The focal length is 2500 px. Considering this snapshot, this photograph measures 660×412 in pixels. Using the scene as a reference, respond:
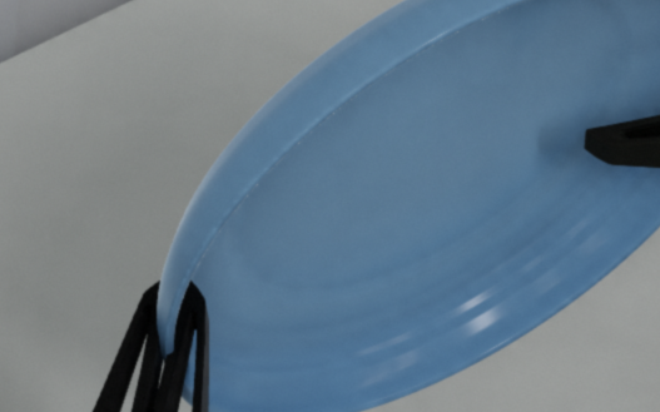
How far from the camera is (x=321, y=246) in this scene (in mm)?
735

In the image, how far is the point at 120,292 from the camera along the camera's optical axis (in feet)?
3.034

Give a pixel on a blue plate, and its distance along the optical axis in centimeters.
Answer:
(365,252), 75.3 centimeters

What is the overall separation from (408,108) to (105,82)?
0.973ft

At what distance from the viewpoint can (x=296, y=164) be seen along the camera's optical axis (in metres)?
0.690

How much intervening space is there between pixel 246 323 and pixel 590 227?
0.121 meters

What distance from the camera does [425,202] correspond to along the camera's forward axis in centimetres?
74.6

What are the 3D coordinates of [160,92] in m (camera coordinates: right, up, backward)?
(-0.065, 0.044, -0.969)

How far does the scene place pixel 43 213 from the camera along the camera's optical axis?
94.3cm

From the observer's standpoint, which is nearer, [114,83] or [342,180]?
[342,180]

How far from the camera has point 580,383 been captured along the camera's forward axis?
0.897 metres

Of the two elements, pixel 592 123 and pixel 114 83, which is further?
pixel 114 83

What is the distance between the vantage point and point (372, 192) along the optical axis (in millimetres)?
725

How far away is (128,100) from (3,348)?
0.114m

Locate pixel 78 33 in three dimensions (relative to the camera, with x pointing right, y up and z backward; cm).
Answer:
(-9.9, 6.8, -98.4)

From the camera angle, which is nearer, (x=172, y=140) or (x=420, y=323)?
(x=420, y=323)

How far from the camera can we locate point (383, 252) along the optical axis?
0.759m

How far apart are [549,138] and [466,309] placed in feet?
0.231
